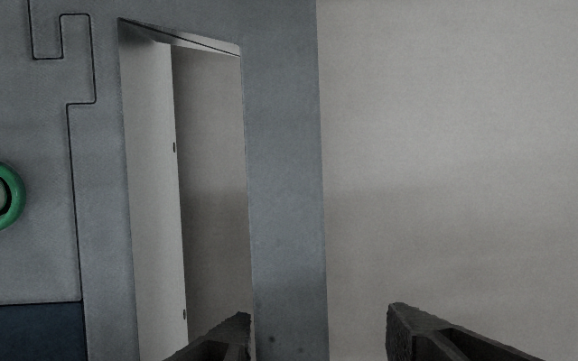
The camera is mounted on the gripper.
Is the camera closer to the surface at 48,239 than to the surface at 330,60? Yes.
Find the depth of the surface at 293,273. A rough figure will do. Approx. 0.13 m.
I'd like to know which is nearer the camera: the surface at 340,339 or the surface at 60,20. The surface at 60,20.
